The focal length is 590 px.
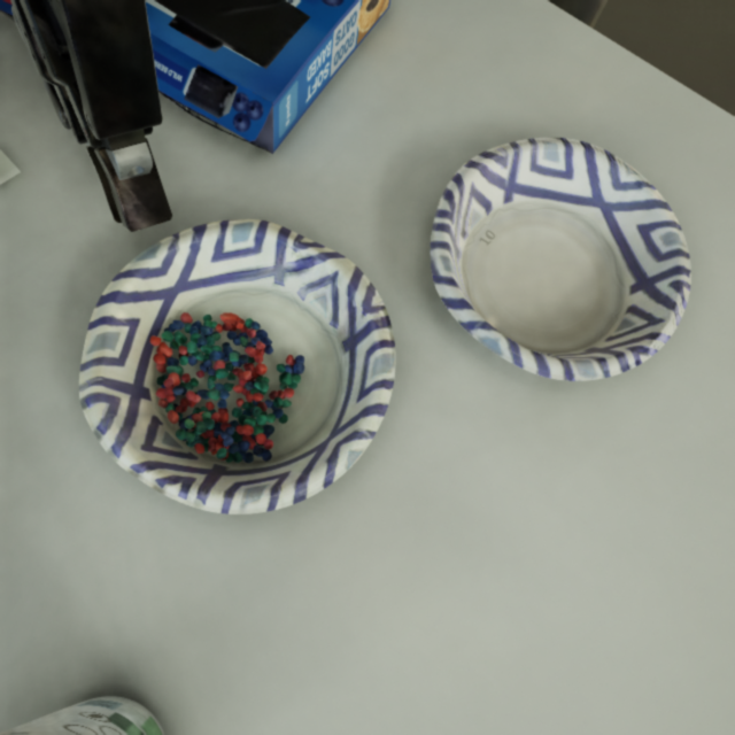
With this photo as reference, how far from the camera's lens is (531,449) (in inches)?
12.74

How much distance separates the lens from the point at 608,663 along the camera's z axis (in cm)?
29.5

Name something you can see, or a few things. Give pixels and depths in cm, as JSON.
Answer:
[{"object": "empty patterned paper bowl", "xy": [519, 236], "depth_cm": 36.2}]

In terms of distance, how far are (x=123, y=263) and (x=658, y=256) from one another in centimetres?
30.6

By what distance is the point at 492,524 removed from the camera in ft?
1.012

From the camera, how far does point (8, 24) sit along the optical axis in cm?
36.5

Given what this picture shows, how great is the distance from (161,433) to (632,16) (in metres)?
1.735

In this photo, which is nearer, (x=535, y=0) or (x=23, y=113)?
(x=23, y=113)

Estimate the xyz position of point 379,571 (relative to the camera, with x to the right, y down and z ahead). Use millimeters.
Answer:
(6, 103, 295)

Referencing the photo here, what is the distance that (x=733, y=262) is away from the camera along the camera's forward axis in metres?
0.378

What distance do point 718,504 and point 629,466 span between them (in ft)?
0.176

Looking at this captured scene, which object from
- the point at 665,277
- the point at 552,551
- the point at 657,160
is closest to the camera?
the point at 552,551

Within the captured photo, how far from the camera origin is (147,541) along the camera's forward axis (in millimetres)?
286

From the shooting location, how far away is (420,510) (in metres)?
0.306

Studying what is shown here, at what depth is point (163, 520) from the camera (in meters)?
0.289

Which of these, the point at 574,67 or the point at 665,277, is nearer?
the point at 665,277

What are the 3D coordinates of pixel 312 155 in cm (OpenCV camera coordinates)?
(-3.4, -13.2, 36.4)

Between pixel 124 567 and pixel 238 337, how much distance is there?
0.127 m
